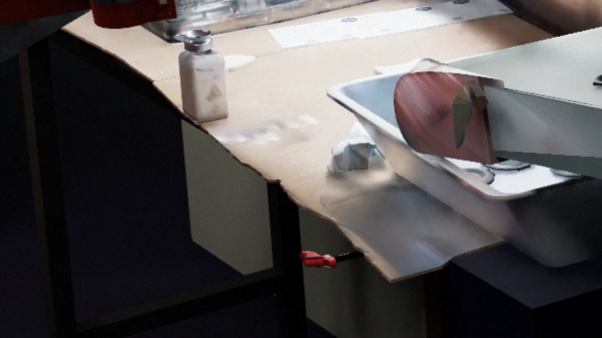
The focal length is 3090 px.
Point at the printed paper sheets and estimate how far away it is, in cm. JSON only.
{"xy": [398, 18], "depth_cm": 431.6}
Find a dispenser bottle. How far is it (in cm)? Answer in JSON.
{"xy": [195, 76], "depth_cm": 394.6}
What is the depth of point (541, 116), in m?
3.248
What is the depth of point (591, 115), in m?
3.159
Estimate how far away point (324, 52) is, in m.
4.197
